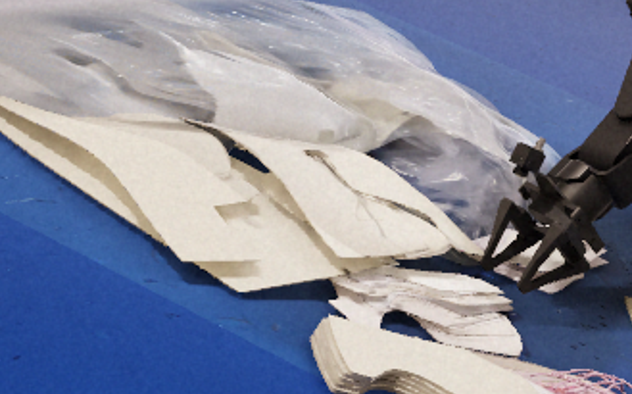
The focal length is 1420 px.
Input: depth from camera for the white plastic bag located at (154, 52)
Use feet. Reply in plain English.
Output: The white plastic bag located at (154, 52) has a depth from the camera of 5.6 feet.
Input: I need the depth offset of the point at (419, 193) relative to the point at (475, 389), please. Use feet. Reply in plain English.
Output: The point at (419, 193) is more remote from the camera than the point at (475, 389) by 1.2 feet.
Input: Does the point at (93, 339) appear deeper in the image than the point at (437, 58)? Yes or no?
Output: No.
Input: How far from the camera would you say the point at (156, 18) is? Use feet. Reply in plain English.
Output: The range from the camera to the point at (156, 18) is 6.1 feet.
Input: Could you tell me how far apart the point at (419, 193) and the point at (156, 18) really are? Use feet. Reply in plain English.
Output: The real-world distance between the point at (419, 193) and the point at (156, 18) is approximately 1.5 feet.
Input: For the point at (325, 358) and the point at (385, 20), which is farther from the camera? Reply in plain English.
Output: Given the point at (325, 358) and the point at (385, 20), the farther one from the lens is the point at (385, 20).
